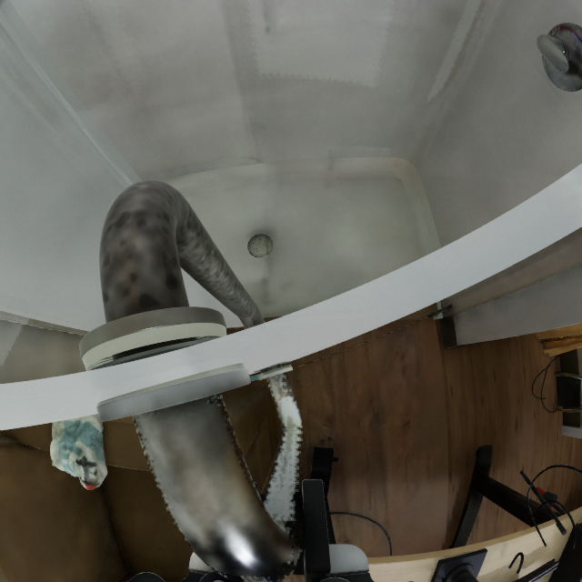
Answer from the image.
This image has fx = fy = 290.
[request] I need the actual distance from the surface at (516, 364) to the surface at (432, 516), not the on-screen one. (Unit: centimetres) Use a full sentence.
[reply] A string stretched from the surface at (516, 364) to the surface at (432, 516) would measure 84.1 centimetres.
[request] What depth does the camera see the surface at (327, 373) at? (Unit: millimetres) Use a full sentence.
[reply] Looking through the camera, the surface at (327, 373) is about 1159 millimetres away.
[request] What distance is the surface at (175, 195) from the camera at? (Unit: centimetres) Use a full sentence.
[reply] The surface at (175, 195) is at a depth of 7.5 centimetres.
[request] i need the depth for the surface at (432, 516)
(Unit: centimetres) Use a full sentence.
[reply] The estimated depth of the surface at (432, 516) from the camera is 97.9 centimetres.
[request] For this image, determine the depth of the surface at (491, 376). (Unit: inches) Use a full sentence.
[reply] From the viewpoint of this photo, the surface at (491, 376) is 44.2 inches away.
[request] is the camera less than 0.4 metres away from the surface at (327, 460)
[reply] No.
